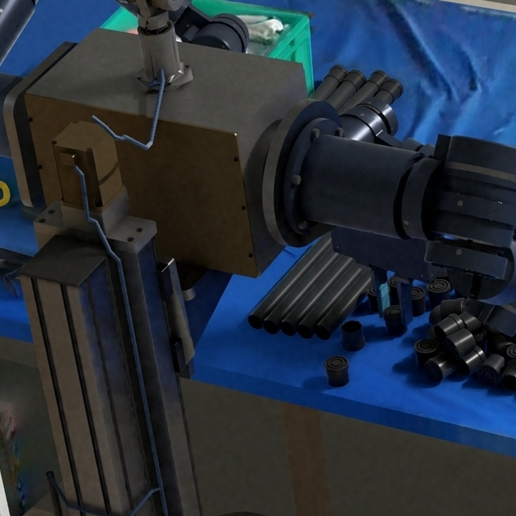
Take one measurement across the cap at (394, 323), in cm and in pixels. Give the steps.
True span ≈ 4.2 cm
Endpoints: (389, 306), (399, 335)
Apparent span = √((399 - 389)² + (335 - 306)²) = 31 px
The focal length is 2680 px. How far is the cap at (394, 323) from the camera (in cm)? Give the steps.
Distance from the camera = focal length × true span / apparent span = 2680 × 4.2 / 31 = 363.1 cm
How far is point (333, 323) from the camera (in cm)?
364.4
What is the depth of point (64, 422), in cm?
317.1
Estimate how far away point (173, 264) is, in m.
3.119
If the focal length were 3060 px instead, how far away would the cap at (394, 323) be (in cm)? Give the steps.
Distance from the camera = focal length × true span / apparent span = 3060 × 4.2 / 31 = 414.6 cm
